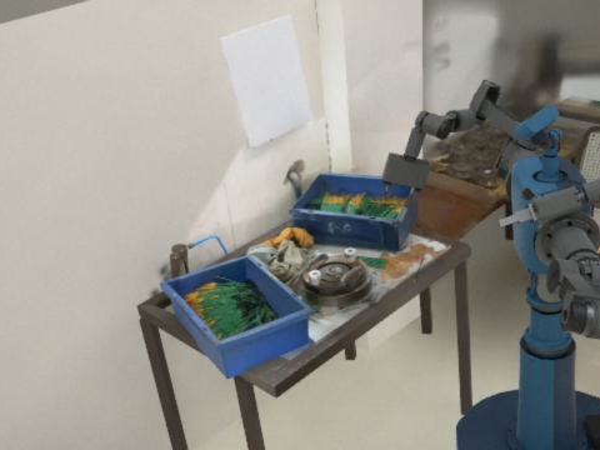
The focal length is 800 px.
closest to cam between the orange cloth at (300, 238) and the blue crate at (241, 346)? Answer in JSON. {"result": "blue crate"}
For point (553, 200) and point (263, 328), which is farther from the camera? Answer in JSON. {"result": "point (263, 328)"}
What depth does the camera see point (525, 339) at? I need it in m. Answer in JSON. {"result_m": 2.40}
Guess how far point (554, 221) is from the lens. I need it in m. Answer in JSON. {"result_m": 2.03}
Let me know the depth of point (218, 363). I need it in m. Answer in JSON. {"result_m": 2.33}
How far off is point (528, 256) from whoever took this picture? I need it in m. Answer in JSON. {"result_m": 2.18}
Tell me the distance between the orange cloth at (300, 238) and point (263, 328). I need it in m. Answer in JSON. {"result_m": 0.65}
